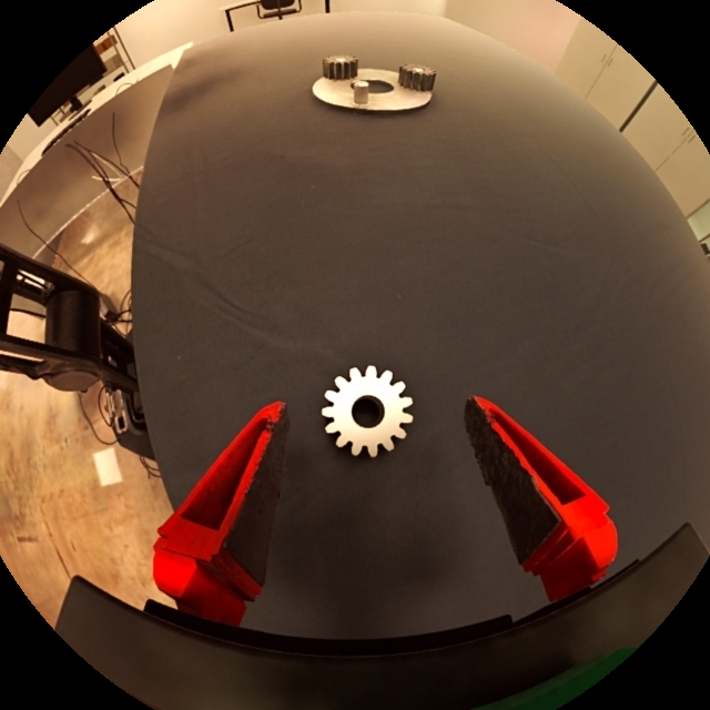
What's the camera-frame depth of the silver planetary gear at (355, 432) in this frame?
approximately 12.4 centimeters
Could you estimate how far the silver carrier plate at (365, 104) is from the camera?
approximately 20.5 centimeters
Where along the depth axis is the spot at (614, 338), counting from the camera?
approximately 16.2 centimeters
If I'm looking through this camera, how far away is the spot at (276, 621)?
approximately 11.9 centimeters
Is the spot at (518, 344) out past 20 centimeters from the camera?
no
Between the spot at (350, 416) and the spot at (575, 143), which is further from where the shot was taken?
the spot at (575, 143)
